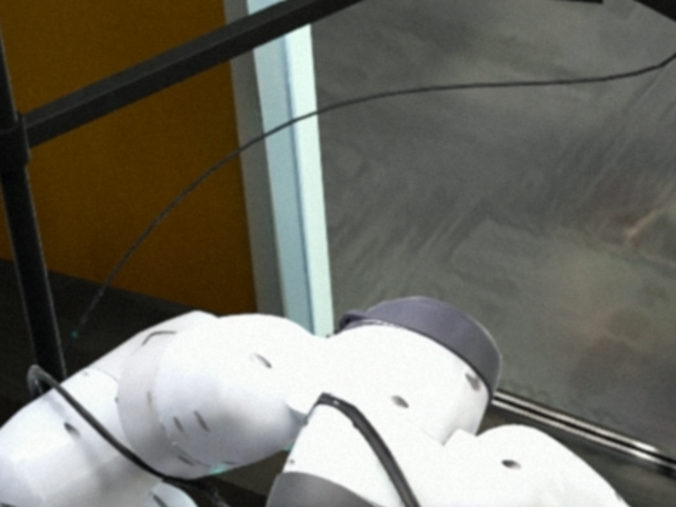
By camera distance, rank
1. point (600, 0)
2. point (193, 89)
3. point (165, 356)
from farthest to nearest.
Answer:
point (193, 89), point (600, 0), point (165, 356)

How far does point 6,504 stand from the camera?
1878 mm

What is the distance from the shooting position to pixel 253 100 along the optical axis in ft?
12.102

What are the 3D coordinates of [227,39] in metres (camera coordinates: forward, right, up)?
(2.320, -0.107, 0.207)

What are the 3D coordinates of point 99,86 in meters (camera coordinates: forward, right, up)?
(2.272, -0.226, 0.158)

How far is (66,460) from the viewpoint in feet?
6.122

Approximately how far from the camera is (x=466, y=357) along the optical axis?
1681 mm

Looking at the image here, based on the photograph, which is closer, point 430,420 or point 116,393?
point 430,420

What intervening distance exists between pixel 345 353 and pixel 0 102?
24.54 inches

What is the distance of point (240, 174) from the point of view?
3822mm

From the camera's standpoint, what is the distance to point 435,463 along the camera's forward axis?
1651 mm

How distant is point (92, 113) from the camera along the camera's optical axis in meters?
2.268

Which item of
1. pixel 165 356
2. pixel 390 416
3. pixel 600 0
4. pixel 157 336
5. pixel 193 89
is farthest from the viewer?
pixel 193 89

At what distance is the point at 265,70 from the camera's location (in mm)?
3593

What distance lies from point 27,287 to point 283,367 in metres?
0.702

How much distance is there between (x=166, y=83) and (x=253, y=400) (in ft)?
2.248

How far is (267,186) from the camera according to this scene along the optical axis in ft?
12.436

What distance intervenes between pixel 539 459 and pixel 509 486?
0.095 ft

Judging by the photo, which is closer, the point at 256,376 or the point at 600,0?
the point at 256,376

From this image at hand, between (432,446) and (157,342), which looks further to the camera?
(157,342)

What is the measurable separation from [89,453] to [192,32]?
6.123 feet

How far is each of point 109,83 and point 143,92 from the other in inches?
1.42

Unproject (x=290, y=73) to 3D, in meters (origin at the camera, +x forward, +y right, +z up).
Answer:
(3.575, -0.070, 0.269)
